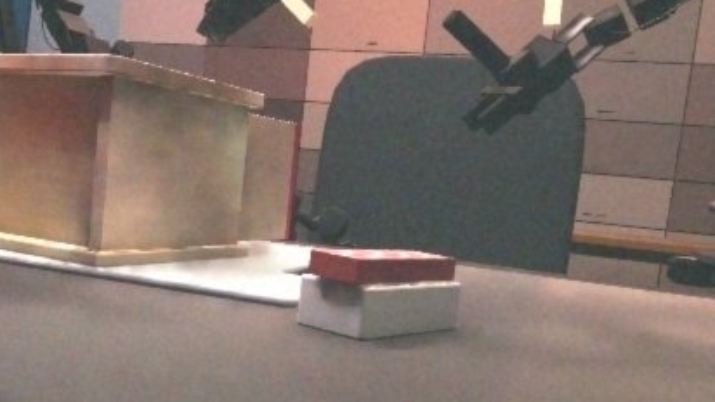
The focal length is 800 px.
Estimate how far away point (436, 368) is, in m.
0.282
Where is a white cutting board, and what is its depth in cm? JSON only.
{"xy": [238, 283], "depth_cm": 41.4}
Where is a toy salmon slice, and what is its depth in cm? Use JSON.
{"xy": [406, 271], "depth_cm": 33.5}
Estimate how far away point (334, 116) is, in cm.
140.1
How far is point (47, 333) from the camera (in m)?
0.276
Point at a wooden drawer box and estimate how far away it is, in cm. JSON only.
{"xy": [58, 136], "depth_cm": 44.0}
